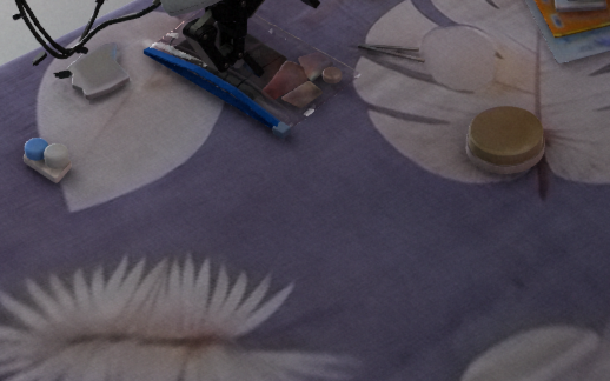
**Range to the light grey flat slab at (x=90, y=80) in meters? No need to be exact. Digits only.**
2.9

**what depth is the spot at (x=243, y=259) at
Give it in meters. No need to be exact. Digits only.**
2.8

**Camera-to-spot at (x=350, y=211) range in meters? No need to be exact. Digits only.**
2.8

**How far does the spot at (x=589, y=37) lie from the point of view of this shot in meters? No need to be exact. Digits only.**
3.0

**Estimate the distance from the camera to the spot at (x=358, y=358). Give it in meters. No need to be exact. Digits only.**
2.6

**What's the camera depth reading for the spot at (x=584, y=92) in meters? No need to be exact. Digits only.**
2.9

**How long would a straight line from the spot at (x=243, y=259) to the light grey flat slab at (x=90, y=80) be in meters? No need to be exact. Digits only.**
0.3

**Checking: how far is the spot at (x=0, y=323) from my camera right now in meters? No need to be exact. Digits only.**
2.7

